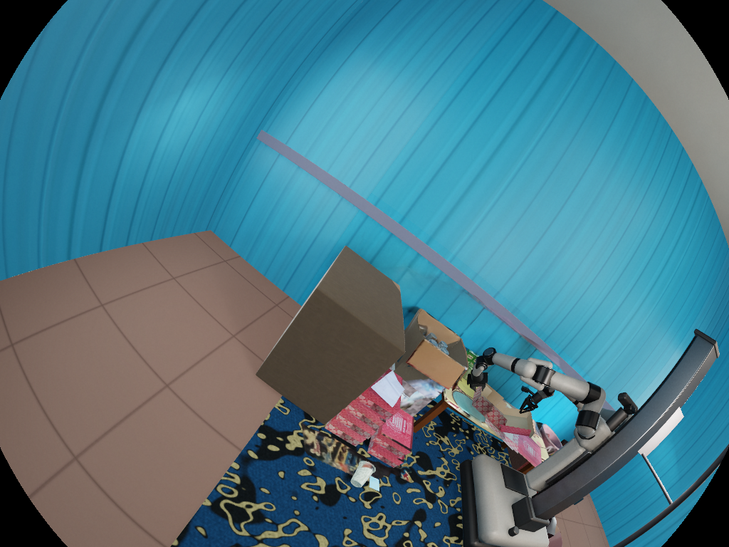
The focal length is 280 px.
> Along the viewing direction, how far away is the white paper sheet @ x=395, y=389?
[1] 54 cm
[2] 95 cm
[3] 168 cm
2
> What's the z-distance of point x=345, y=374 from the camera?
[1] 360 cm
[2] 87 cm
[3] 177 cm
2
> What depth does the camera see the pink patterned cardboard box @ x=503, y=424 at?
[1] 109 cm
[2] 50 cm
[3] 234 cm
1
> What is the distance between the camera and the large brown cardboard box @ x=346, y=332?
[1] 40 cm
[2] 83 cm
2
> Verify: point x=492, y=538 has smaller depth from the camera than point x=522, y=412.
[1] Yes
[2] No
1
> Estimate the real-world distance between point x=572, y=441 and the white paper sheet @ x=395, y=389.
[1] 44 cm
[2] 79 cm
2
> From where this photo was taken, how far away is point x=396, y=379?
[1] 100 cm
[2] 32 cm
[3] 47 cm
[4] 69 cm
1
